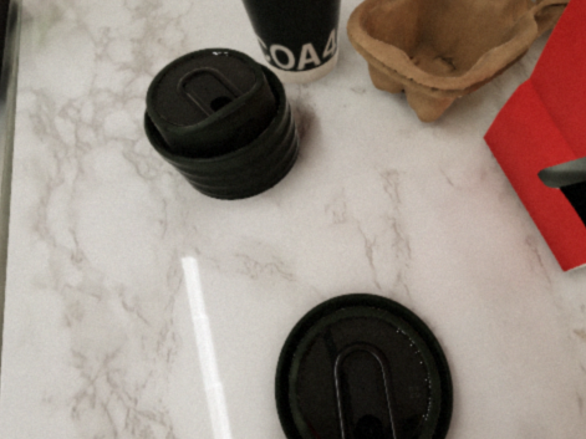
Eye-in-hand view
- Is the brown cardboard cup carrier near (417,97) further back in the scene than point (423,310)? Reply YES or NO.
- YES
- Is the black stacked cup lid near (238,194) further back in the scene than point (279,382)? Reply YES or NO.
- YES
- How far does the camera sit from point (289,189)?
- It's roughly 20 centimeters from the lens.
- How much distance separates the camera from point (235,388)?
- It's about 15 centimeters away.
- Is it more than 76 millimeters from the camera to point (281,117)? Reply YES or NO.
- YES
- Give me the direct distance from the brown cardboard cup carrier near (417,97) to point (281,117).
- Roughly 9 centimeters.
